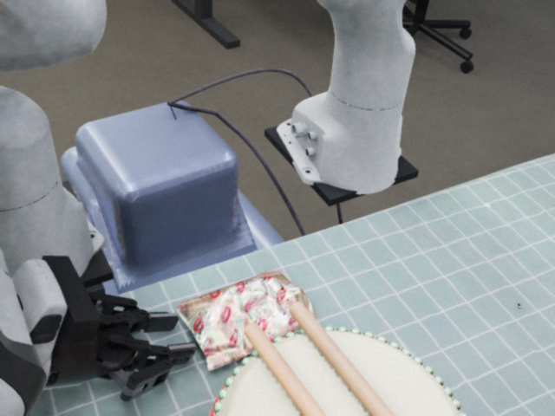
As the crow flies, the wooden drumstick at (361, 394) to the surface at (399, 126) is 51.1 centimetres.
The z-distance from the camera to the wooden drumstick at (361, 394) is 50.7 centimetres.
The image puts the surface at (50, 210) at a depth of 68.5 centimetres.
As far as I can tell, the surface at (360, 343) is 55.9 centimetres from the camera.
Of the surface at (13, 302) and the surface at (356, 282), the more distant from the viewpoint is the surface at (356, 282).
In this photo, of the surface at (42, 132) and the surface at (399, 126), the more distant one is the surface at (399, 126).
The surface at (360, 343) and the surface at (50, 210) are 37.4 centimetres apart.
